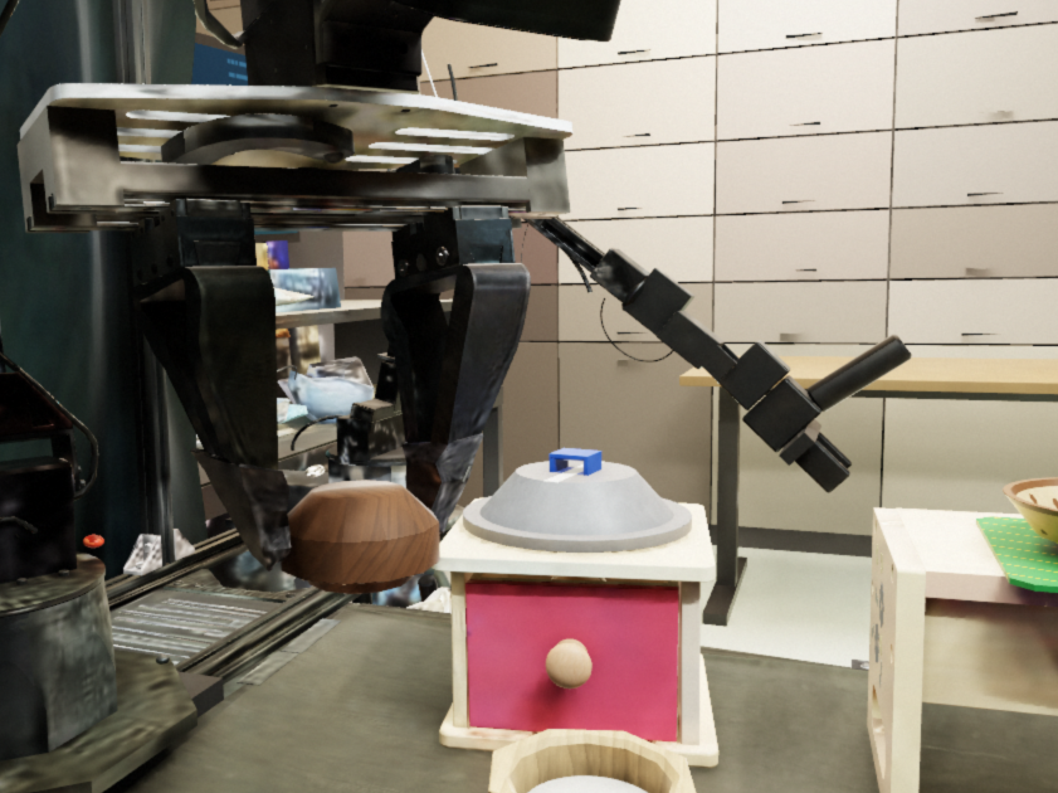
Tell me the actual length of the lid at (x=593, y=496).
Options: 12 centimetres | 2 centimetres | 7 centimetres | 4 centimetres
12 centimetres
